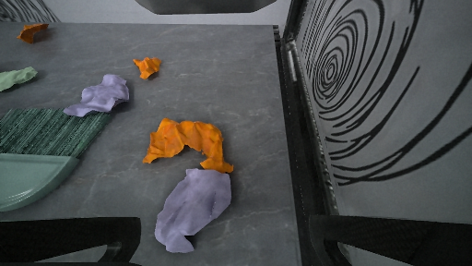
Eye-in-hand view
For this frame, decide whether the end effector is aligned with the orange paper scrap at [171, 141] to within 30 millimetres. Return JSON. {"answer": false}
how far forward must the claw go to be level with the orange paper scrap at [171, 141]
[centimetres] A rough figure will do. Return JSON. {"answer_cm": 6}
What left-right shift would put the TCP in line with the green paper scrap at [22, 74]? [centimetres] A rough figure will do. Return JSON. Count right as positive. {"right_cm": -33}
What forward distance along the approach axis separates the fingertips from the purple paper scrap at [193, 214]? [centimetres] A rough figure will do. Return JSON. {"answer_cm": 3}
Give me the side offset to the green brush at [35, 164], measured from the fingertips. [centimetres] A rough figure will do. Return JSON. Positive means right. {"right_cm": -20}
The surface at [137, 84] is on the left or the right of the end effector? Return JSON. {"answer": "left"}
